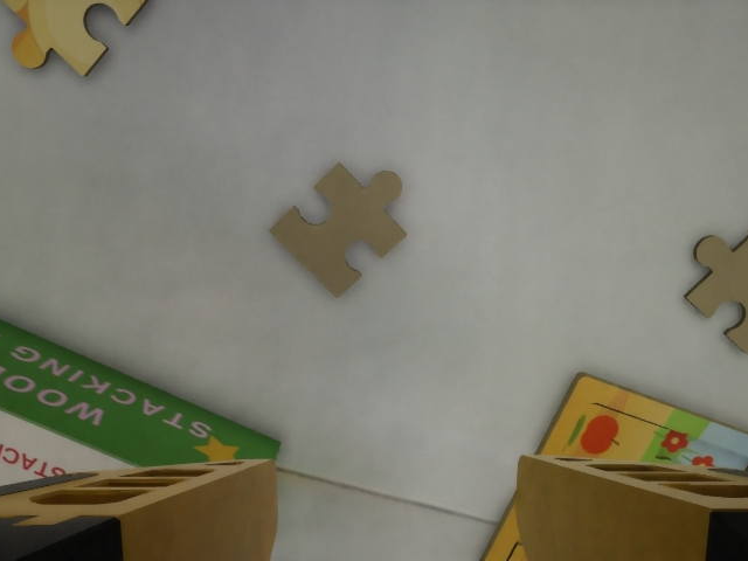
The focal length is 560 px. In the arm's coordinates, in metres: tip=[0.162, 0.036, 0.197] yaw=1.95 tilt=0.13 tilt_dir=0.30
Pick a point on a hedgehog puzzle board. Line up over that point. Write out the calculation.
Hedgehog puzzle board: pixel (714, 436)
Spot straight below the gripper: (393, 283)
Error right in the image ≈ 0.151 m
Error up in the image ≈ -0.072 m
Image right, in the arm's axes = (cos(yaw), sin(yaw)) = (cos(1.95), sin(1.95)) = (-0.370, 0.929)
Image up, in the arm's axes = (-sin(yaw), cos(yaw)) = (-0.929, -0.370)
Move = error right · image right + error up · image up = 0.151 · (-0.370, 0.929) + (-0.072) · (-0.929, -0.370) = (0.011, 0.167) m
Goal = tip + move = (0.162, 0.036) + (0.011, 0.167) = (0.173, 0.203) m
Length of the move = √(0.011² + 0.167²) = 0.167 m
Already lined up (within 0.02 m)? 0.167 ≥ 0.02, so no
